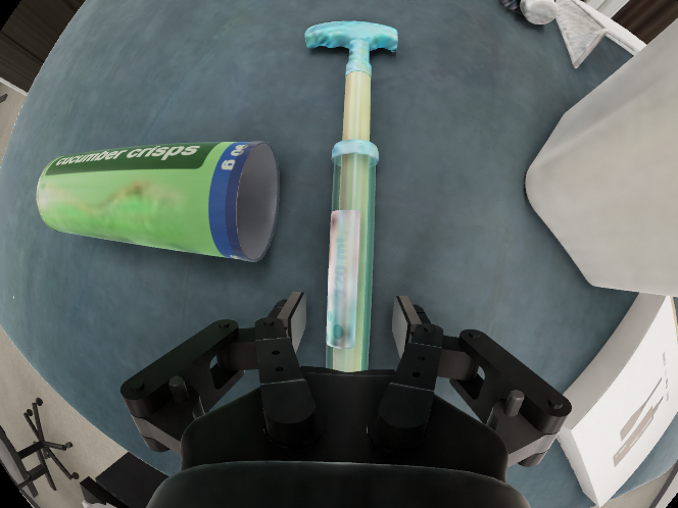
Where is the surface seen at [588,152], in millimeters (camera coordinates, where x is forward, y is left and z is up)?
(101, -132, 53)

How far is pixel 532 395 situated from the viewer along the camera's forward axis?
6.4 centimetres

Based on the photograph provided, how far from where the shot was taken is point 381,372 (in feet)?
0.281

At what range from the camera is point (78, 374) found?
0.625ft

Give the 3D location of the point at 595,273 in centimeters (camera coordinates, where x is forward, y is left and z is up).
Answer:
(15.2, -19.5, -1.7)

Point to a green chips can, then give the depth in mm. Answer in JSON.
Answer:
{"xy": [130, 210], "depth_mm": 125}

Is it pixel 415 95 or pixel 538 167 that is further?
pixel 415 95

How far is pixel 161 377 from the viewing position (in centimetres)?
7.0

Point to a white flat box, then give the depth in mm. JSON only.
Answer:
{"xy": [635, 364], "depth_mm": 129}

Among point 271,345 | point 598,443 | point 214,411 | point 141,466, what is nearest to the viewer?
point 214,411

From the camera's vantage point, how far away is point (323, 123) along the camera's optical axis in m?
0.187

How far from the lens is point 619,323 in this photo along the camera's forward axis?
169mm

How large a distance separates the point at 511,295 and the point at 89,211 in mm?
291

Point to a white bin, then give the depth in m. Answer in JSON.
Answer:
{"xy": [665, 205], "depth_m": 0.065}

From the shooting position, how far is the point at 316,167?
0.186 meters

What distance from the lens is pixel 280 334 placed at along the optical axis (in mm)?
105

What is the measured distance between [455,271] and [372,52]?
0.183 metres

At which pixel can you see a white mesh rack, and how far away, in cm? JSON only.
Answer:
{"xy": [580, 26], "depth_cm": 14.9}

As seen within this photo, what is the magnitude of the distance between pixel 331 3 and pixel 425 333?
283mm

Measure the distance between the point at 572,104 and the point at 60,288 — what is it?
0.549 meters

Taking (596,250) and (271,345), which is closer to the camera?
(271,345)
